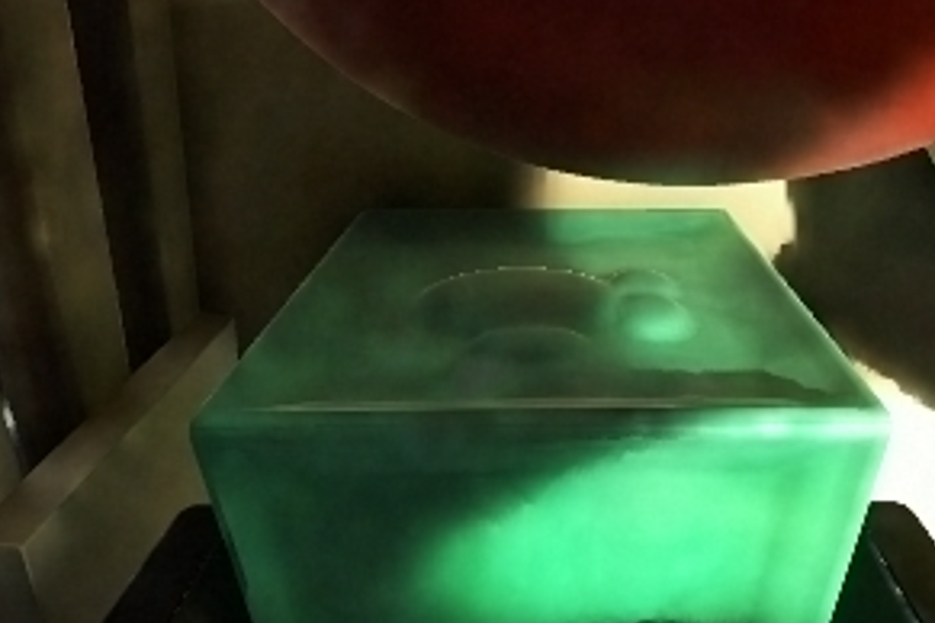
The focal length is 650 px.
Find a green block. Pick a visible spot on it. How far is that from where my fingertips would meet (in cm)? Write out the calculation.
Where the fingertips would meet: pixel (543, 521), depth ≈ 8.0 cm
Green block: pixel (551, 399), depth ≈ 5.4 cm
Ahead = object depth - fingertip depth = 5.4 - 8.0 = -2.6 cm
Right of the fingertips ≈ 0.1 cm
Down from the fingertips ≈ -1.6 cm
Straight-line distance = sqrt(ahead^2 + right^2 + down^2) = sqrt((-2.6)^2 + 0.1^2 + (-1.6)^2) = 3.1 cm
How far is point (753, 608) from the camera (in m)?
0.062
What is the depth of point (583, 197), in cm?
9.4
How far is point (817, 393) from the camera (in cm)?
5.4
